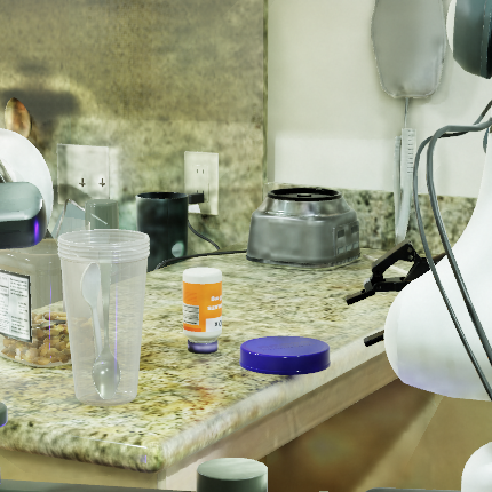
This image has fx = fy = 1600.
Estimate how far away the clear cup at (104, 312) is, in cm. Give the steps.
Real size ≈ 20.6 cm
Endpoints: (104, 228), (104, 406)
Size in the image = 406 − 228 = 178 px
Distance from the camera = focal length × real size / size in the image = 1600 × 20.6 / 178 = 185.2 cm
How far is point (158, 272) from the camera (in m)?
2.591
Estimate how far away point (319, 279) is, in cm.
254.3
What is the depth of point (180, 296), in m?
2.407
